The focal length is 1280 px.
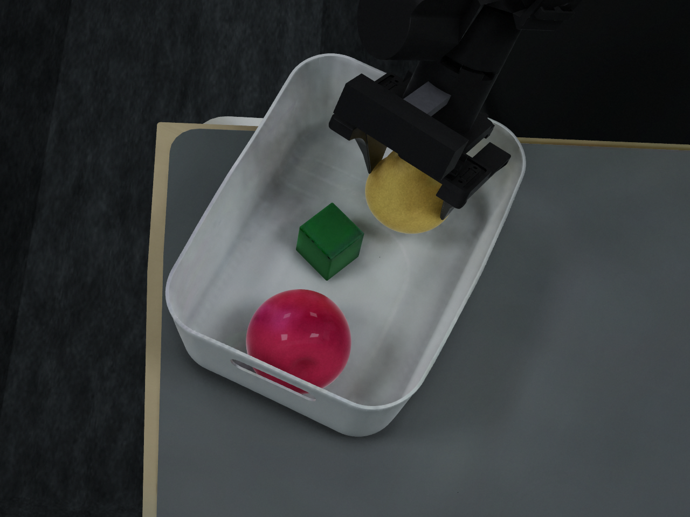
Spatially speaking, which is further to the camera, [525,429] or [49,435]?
[49,435]

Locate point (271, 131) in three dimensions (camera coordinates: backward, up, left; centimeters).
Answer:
(-105.4, 10.5, 6.0)

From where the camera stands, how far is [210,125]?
3.735 feet

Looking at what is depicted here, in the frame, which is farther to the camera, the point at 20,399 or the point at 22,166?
the point at 22,166

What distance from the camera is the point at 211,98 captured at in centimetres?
207.9

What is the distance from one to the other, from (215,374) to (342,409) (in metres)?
0.13

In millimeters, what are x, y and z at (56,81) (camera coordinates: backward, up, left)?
(-2066, 287, 467)

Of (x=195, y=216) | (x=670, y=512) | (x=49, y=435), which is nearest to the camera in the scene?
(x=670, y=512)

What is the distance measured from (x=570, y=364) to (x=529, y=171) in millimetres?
186

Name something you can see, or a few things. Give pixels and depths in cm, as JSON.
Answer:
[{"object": "green cube", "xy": [317, 236], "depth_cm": 104.5}]

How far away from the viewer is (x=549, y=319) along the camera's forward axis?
1081mm

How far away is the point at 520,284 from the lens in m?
1.09

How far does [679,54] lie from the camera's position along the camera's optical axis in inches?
76.26

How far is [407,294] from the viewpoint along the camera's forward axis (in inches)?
42.31

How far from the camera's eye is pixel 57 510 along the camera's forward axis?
5.757 ft

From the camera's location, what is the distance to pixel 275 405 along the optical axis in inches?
40.30

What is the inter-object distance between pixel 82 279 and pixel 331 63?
3.097ft

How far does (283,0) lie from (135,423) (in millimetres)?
790
